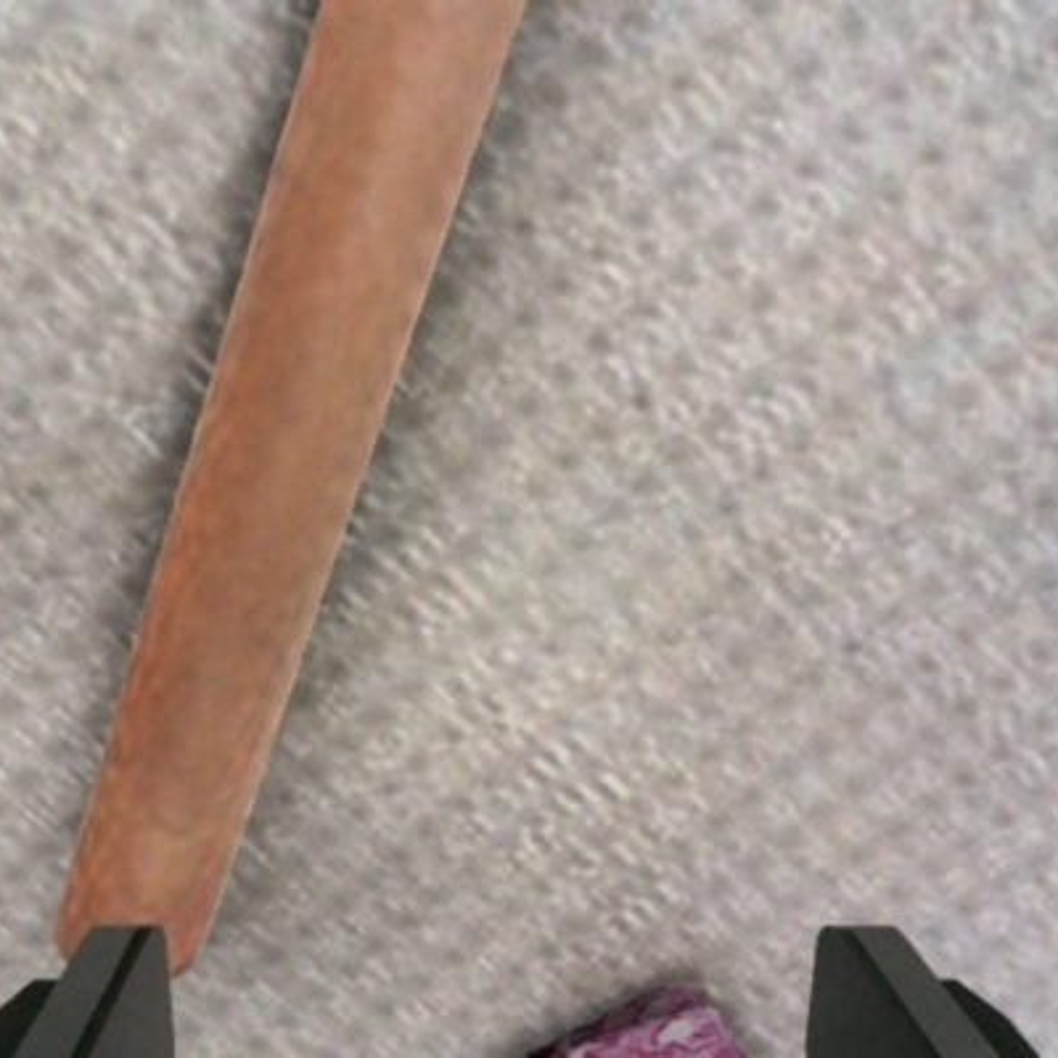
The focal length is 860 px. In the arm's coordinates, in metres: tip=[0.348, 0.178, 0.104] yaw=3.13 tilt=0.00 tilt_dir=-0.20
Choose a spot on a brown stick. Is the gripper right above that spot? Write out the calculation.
Brown stick: pixel (353, 181)
Where the gripper would land: (473, 749)
Error right in the picture ≈ -0.017 m
Error up in the picture ≈ 0.090 m
Picture right, in the arm's axes = (cos(yaw), sin(yaw)) = (cos(3.13), sin(3.13)) = (-1.000, 0.012)
Picture up, in the arm's axes = (-sin(yaw), cos(yaw)) = (-0.012, -1.000)
Move = error right × picture right + error up × picture up = -0.017 × (-1.000, 0.012) + 0.090 × (-0.012, -1.000) = (0.016, -0.090) m
Target = tip + move = (0.348, 0.178) + (0.016, -0.090) = (0.364, 0.088) m
Length of the move = √(0.016² + (-0.090)²) = 0.091 m
Lined up (within 0.02 m)? 0.091 ≥ 0.02, so no
